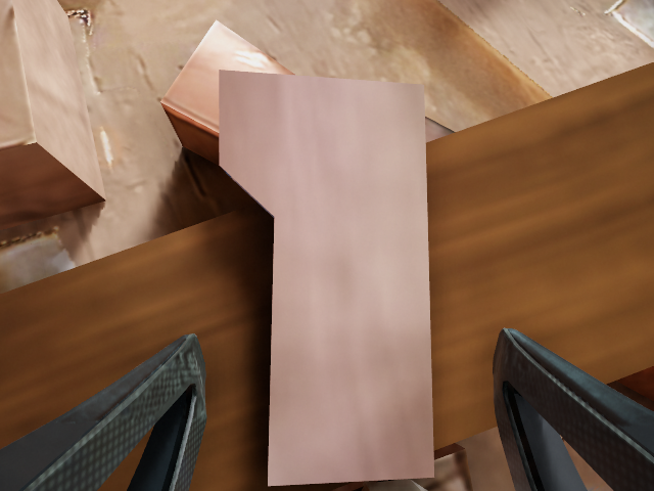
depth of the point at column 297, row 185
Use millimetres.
108
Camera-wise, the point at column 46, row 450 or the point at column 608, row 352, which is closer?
point at column 46, row 450
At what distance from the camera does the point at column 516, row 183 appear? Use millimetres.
117
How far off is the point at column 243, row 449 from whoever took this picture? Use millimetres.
109
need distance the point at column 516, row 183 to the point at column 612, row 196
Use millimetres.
29
